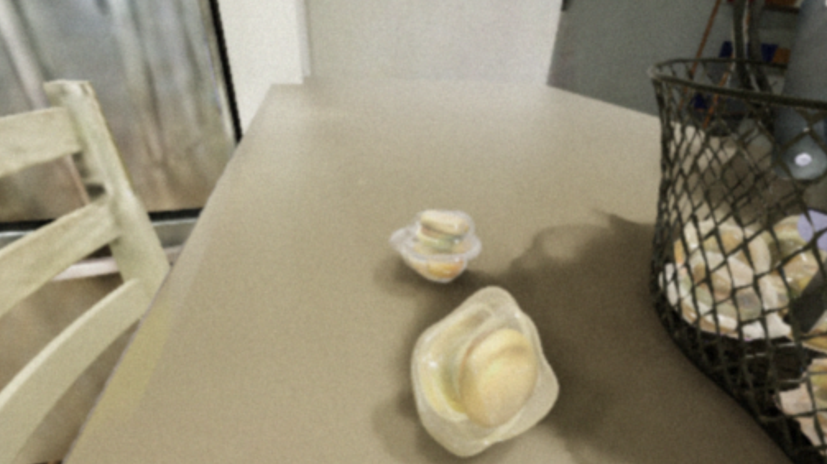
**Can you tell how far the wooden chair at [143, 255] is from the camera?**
That's 43.9cm.

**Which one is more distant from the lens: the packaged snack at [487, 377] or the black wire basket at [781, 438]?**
The black wire basket.

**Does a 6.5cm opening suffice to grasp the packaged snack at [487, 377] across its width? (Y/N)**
Y

